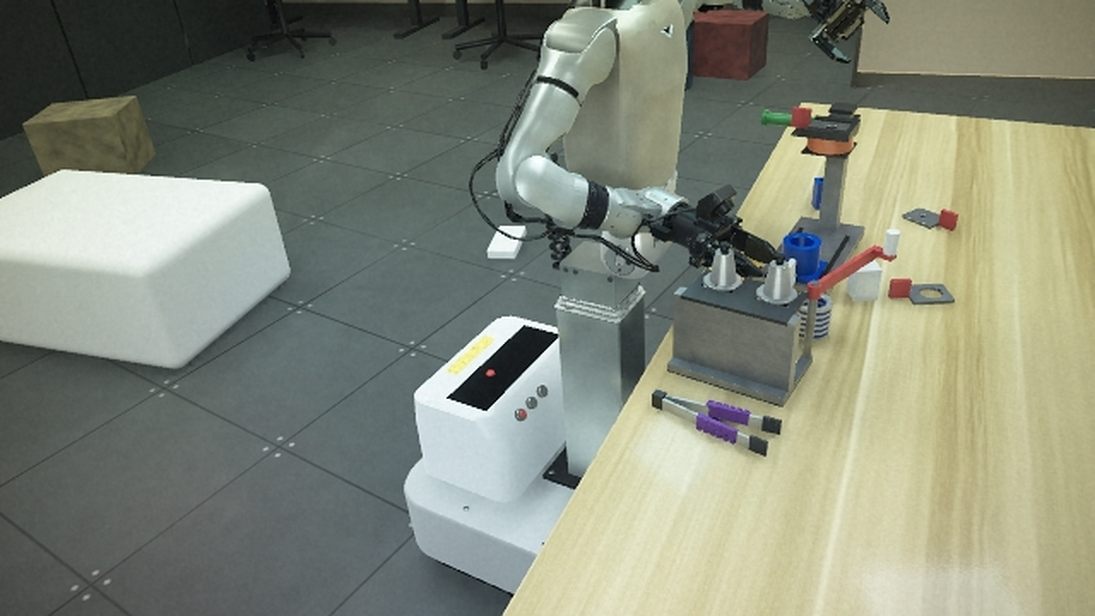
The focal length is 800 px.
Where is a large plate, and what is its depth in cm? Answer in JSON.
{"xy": [909, 291], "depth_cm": 104.7}
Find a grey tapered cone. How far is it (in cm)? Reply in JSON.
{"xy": [770, 295], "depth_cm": 87.7}
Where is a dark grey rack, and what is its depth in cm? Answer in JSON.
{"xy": [719, 337], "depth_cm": 90.2}
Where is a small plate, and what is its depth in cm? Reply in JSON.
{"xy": [919, 218], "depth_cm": 123.4}
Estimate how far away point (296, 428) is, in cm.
209.3
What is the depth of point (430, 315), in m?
2.53
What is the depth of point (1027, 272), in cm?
108.6
